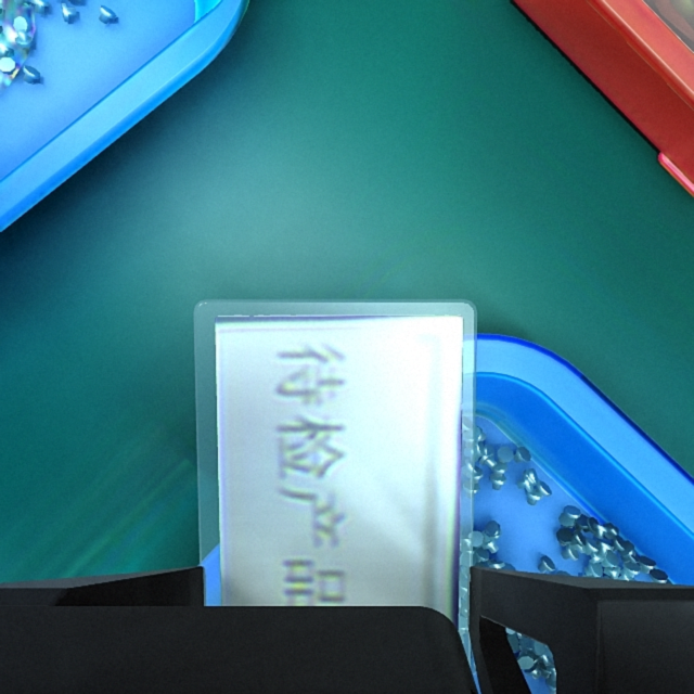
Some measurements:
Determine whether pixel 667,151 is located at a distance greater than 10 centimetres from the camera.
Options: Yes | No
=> Yes
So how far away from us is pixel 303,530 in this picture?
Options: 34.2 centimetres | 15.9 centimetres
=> 15.9 centimetres
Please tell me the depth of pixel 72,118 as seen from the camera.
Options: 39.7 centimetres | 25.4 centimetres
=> 25.4 centimetres
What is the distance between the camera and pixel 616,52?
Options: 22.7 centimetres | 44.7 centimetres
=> 22.7 centimetres
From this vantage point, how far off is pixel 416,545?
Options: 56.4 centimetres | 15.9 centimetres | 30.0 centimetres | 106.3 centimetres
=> 15.9 centimetres
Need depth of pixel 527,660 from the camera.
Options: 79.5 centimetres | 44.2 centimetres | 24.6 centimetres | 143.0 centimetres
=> 24.6 centimetres
